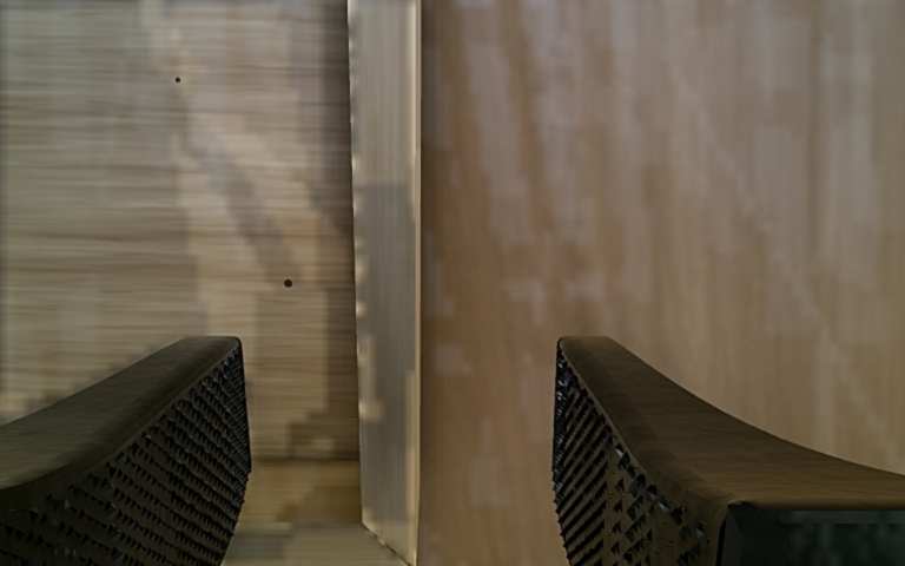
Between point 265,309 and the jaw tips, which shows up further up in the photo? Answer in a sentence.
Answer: Point 265,309 is further up in the photo.
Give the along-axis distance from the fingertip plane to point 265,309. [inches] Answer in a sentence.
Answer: The fingertips would come level with point 265,309 after a forward move of 1.1 inches.
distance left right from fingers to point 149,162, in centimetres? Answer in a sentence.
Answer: The TCP must translate sideways to align with point 149,162, by 3.9 centimetres left.
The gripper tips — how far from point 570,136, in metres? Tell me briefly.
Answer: The separation between the fingertips and point 570,136 measures 0.054 metres.
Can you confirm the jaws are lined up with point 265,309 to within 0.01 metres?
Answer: No.
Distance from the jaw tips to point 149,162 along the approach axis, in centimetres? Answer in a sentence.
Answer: To be level with point 149,162, the gripper must still advance 2.7 centimetres.
